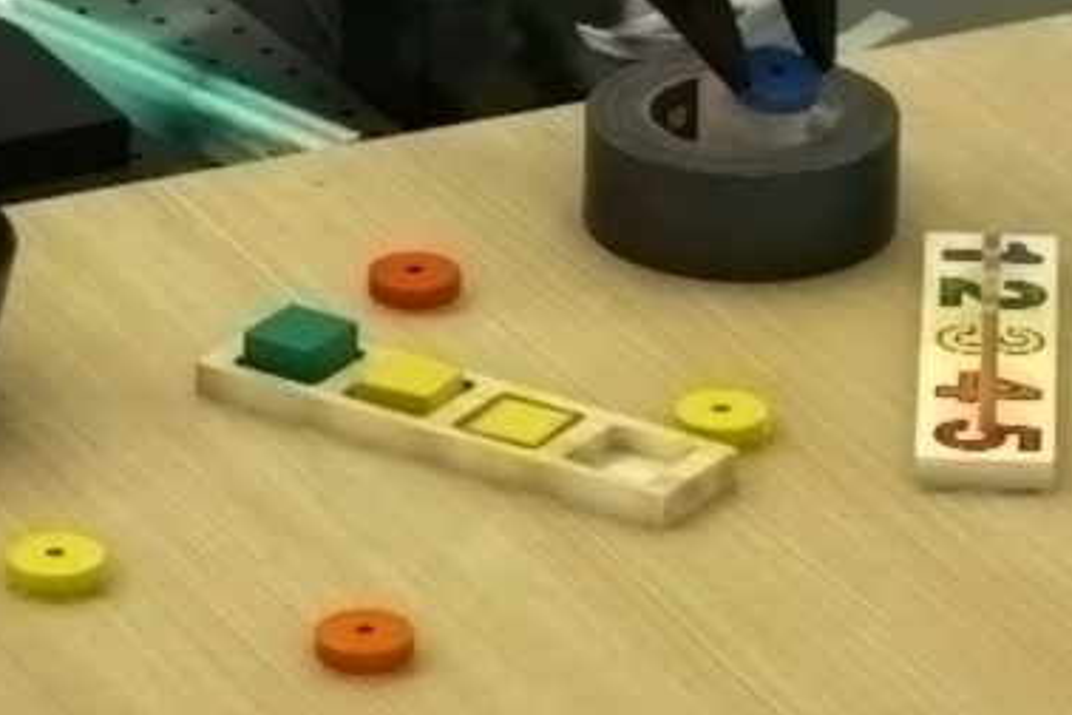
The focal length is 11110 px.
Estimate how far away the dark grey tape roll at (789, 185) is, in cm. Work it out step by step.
True size ≈ 12.6 cm
Opposite edges: (584, 162), (898, 174)
Size in pixels = √((898 − 584)² + (174 − 162)²) = 314 px
Distance = focal length × true size / size in pixels = 11110 × 12.6 / 314 = 445.8 cm
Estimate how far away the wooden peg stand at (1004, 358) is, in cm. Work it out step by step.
True size ≈ 5.3 cm
Opposite edges: (919, 355), (1054, 360)
Size in pixels = √((1054 − 919)² + (360 − 355)²) = 135 px
Distance = focal length × true size / size in pixels = 11110 × 5.3 / 135 = 436.2 cm
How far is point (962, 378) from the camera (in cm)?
431.2
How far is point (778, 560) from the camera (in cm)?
418.6
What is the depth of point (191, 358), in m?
4.341
